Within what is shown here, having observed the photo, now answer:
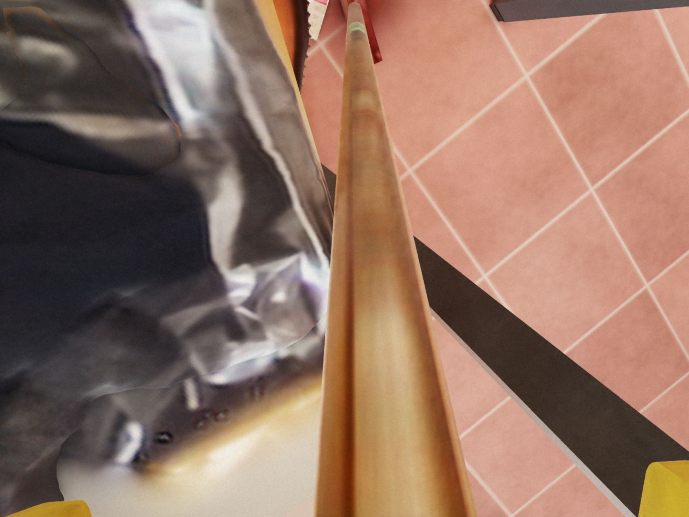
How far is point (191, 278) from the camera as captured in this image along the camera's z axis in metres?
0.198

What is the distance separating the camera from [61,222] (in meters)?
0.179

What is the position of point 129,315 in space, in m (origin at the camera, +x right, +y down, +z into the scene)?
(-0.068, 0.018, 0.201)

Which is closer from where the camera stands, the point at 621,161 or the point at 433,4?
the point at 433,4

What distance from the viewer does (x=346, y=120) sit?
0.290 metres

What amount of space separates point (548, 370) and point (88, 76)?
33.9 centimetres

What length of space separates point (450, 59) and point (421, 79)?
71 millimetres

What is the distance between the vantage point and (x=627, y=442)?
34.4 centimetres

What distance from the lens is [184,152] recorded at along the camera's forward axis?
0.195 m

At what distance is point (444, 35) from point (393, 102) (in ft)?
0.534

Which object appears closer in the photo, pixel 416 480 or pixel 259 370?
pixel 416 480

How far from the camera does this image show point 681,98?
1429 mm

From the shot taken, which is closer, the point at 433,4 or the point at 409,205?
the point at 433,4

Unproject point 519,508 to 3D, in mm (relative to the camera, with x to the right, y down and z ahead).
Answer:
(462, 658, 1684)

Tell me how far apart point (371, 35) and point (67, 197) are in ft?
3.493

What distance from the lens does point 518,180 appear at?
1393 millimetres

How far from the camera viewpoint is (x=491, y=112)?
1331mm
